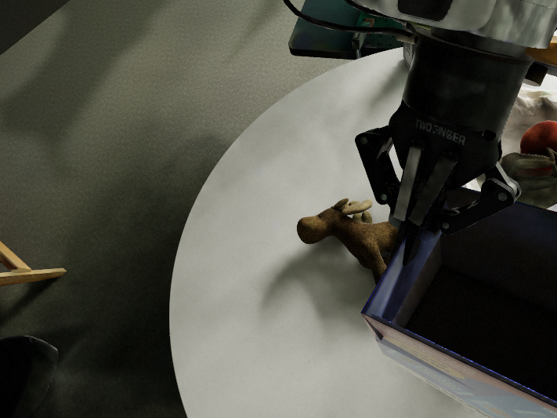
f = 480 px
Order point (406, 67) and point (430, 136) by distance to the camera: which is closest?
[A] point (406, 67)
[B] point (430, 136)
B
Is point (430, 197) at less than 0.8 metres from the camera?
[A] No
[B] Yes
B
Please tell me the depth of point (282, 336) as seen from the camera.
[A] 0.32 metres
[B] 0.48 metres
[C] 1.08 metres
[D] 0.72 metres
D
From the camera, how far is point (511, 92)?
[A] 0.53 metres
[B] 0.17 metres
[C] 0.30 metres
C
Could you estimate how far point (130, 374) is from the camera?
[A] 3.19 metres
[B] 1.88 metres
B
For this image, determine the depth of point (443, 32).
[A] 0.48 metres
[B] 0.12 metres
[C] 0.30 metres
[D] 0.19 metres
C
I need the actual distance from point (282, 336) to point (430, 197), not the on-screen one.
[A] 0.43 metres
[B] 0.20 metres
A
